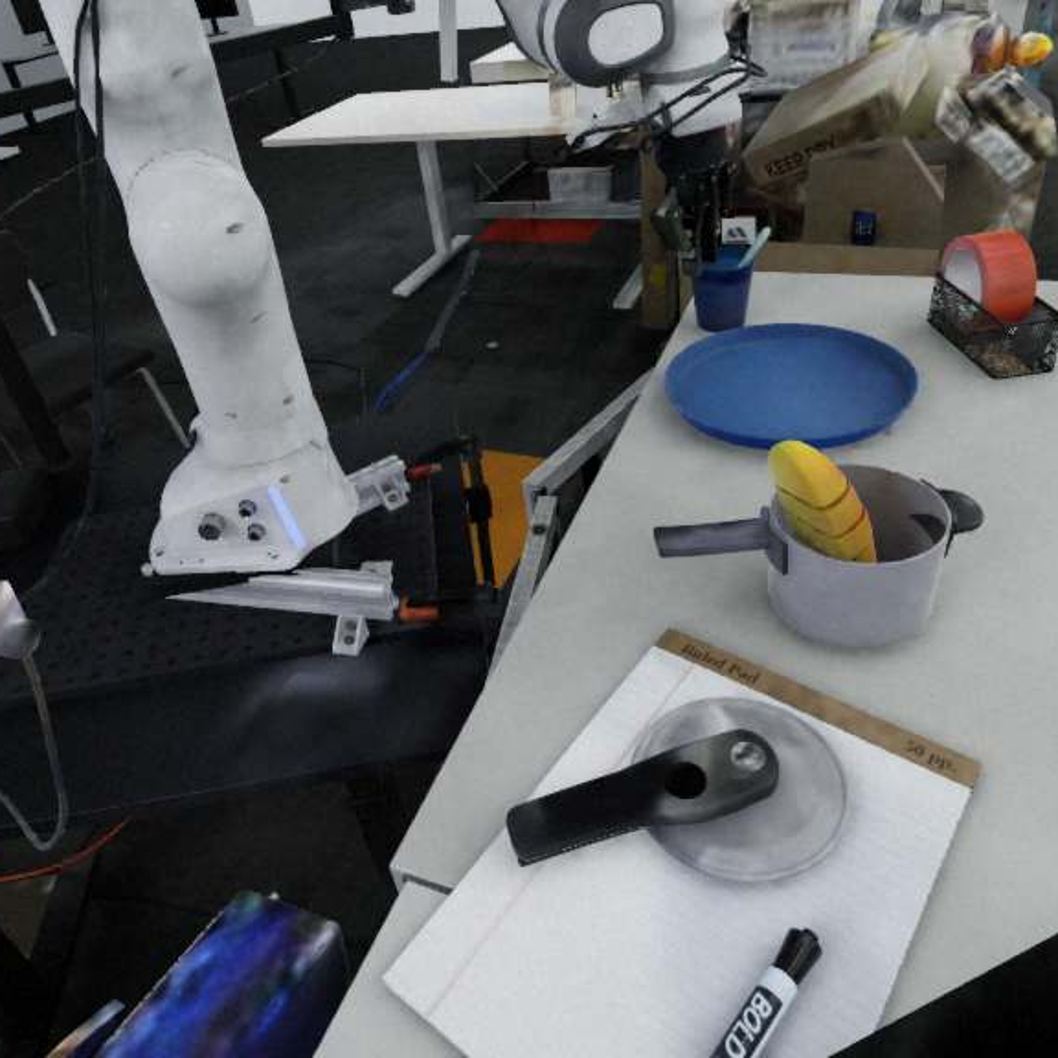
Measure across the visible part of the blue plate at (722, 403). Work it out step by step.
Actual span ≈ 25.0 cm
Edges: (664, 386), (917, 386)
Apparent span = 917 - 664 = 253 px
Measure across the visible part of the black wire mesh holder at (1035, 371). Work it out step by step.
Actual span ≈ 15.1 cm
Edges: (927, 314), (1057, 348)
Apparent span = √((1057 - 927)² + (348 - 314)²) = 134 px
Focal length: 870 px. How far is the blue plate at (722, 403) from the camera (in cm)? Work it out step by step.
Distance = focal length × actual span / apparent span = 870 × 25.0 / 253 = 86.0 cm
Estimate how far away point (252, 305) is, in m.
0.740
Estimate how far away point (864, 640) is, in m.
0.604
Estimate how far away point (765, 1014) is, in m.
0.414
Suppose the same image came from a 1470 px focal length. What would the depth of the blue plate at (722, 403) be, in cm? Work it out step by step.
Distance = focal length × actual span / apparent span = 1470 × 25.0 / 253 = 145.3 cm
